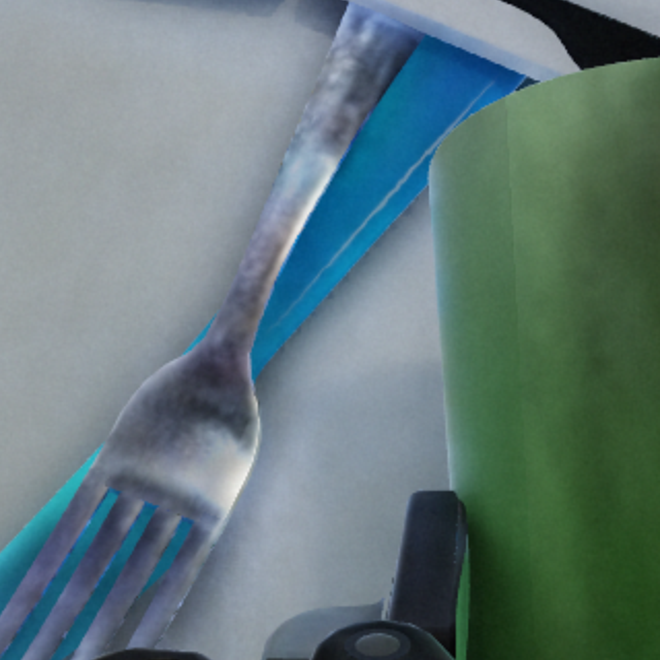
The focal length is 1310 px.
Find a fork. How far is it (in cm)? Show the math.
Position in the image: (186, 419)
Endpoints: (137, 389), (257, 459)
Span in pixels = sqrt((257 - 137)^2 + (459 - 389)^2) = 139 px
True span ≈ 2.4 cm
Depth = focal length * true span / span in pixels = 1310 * 2.4 / 139 = 22.6 cm
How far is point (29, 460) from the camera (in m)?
0.225
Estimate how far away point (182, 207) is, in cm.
24.5
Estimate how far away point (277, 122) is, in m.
0.252
